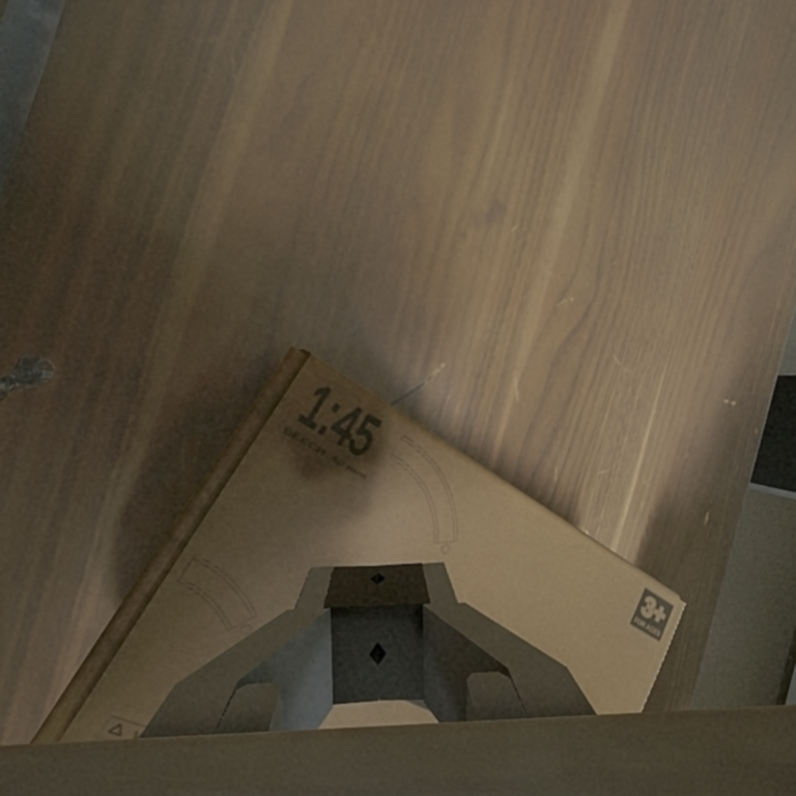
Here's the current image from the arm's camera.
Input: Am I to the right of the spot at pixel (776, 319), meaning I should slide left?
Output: No
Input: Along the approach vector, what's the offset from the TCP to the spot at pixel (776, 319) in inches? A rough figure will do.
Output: 7
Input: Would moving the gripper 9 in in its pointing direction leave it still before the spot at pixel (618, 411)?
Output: No
